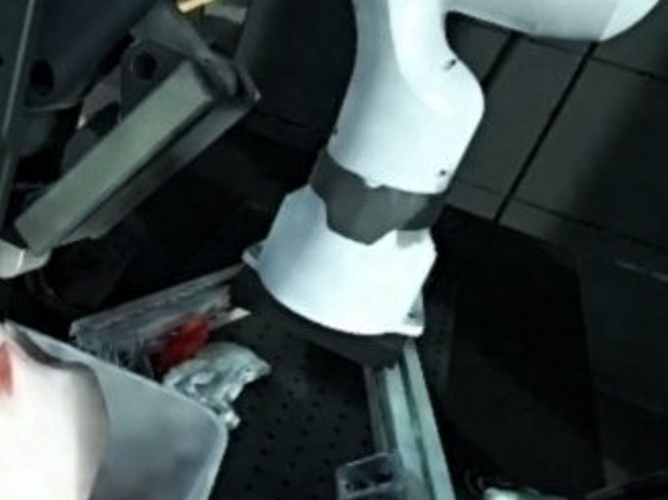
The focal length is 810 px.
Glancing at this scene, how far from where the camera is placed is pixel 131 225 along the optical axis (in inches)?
39.10

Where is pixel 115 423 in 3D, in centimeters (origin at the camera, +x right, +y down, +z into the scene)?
(-13.5, 10.9, 49.2)

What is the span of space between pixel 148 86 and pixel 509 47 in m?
0.682

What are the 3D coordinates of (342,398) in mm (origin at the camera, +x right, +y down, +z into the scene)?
(2, 142, 802)

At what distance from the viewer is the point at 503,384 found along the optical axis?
98.0 centimetres

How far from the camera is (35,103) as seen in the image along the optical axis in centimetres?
18.7

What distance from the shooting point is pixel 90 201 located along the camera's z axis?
181mm

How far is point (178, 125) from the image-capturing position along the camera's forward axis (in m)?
0.173

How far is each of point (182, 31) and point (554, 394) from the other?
2.911 feet

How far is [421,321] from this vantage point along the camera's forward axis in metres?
0.851

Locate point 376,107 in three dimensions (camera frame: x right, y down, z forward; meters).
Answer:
(0.026, -0.118, 0.736)

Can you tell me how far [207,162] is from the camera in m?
1.285

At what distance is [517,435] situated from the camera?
2.929ft

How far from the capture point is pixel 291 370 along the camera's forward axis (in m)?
0.812
